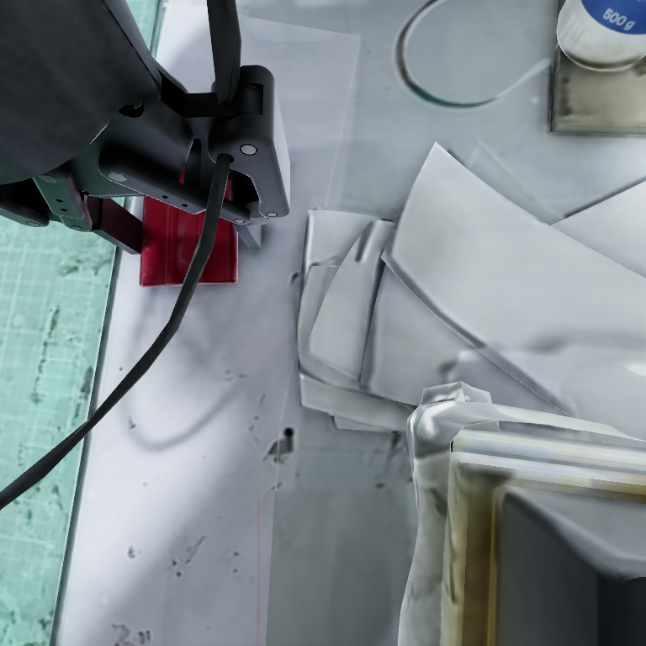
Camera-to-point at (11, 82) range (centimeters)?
7.0 centimeters
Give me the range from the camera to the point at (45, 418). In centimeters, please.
20.1 centimeters
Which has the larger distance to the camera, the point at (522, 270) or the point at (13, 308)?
the point at (13, 308)
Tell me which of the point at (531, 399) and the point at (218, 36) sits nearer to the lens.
the point at (218, 36)
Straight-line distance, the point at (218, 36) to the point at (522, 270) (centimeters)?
17.2 centimeters
